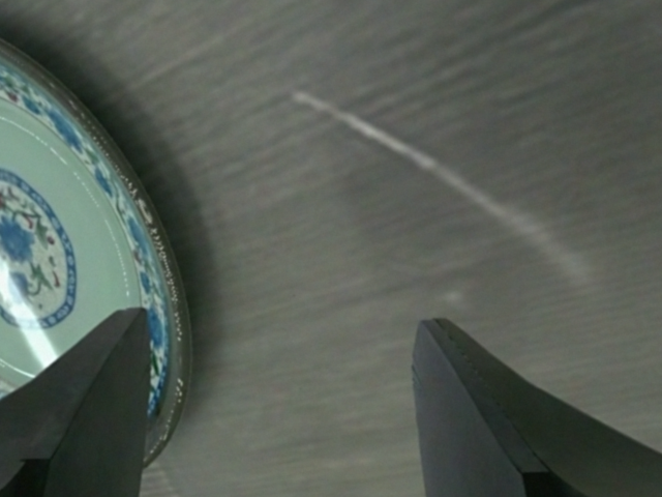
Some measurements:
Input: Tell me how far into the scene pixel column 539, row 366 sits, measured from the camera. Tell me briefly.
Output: 0.215 meters, roughly.
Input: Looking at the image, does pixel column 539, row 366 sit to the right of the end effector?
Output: yes
